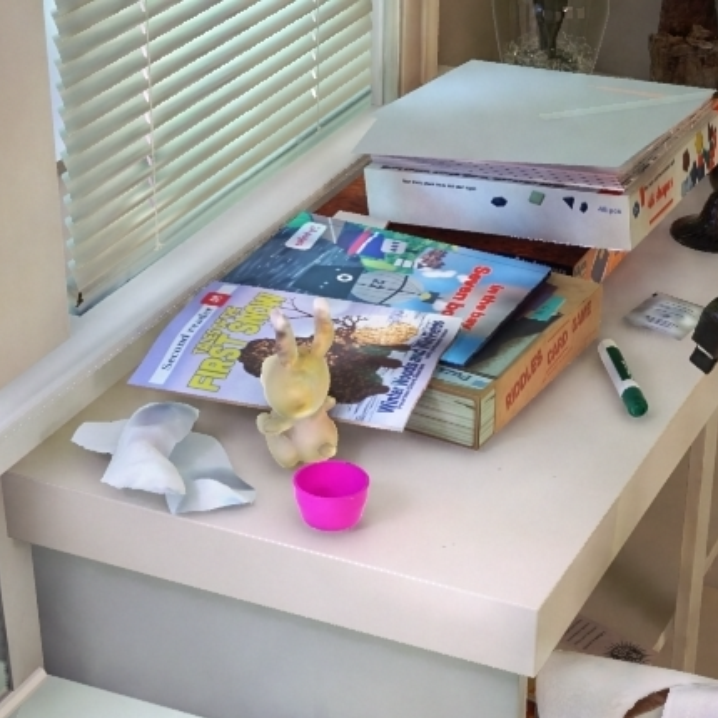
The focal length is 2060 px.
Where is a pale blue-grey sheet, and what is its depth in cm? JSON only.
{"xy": [518, 107], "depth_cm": 199.8}
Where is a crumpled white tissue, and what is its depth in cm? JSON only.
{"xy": [157, 453], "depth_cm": 157.5}
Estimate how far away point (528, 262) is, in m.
1.865
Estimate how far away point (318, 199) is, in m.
2.008
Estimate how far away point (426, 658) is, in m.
1.601
